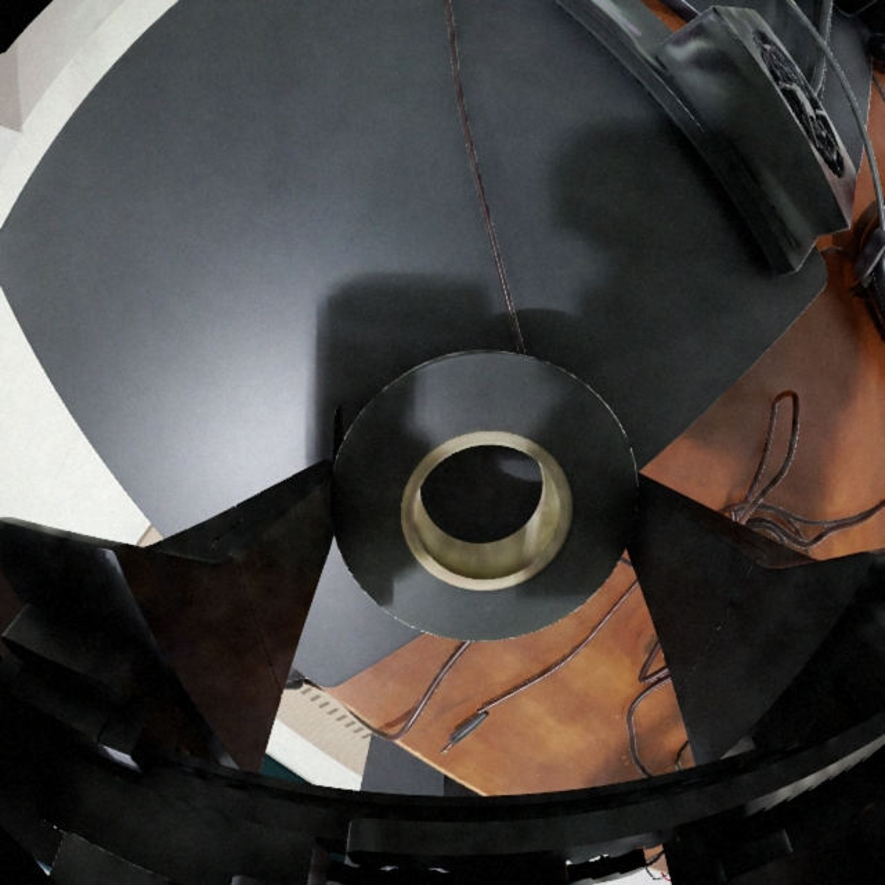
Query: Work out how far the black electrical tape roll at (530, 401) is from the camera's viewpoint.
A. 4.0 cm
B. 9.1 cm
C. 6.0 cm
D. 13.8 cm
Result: B.
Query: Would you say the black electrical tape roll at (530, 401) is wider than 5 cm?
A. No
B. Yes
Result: B.
